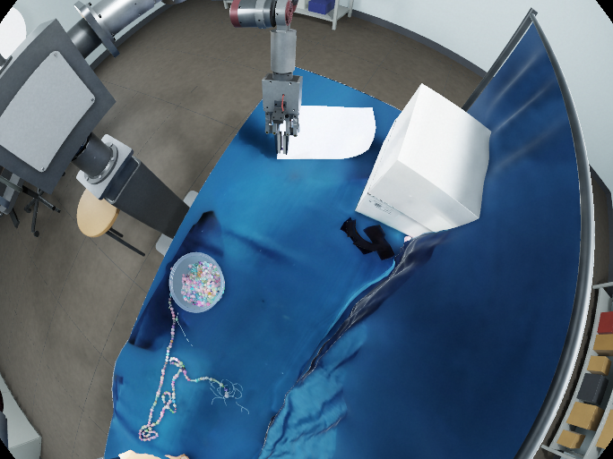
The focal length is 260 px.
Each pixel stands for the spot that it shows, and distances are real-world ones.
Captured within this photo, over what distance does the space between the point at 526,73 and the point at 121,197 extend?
1.067 m

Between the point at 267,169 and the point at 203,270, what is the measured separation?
32.2 cm

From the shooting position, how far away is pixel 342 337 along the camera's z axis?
0.415 metres

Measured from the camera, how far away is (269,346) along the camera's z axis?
56.9cm

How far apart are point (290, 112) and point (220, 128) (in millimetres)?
1281

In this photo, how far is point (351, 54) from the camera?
185.7 cm

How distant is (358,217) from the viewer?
65.9 centimetres

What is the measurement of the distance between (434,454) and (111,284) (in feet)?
5.867

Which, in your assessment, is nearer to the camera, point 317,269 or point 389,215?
point 389,215

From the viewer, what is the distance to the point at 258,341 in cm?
57.2

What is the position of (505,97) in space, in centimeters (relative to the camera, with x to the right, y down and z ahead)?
(45.2, -30.0, 39.9)

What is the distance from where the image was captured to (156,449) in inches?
17.87

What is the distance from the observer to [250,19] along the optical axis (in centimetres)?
34.7

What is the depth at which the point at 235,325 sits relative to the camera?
1.902 ft

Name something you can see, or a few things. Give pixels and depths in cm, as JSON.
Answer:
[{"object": "white box", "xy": [430, 139], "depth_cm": 43.2}, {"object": "clear bowl", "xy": [179, 267], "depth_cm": 56.3}, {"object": "black cloth strip", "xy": [383, 245], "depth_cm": 63.5}]

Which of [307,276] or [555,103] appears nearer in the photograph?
[555,103]

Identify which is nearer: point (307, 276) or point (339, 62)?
point (307, 276)

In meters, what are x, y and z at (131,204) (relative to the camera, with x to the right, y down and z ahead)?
(-0.550, -0.079, 0.669)
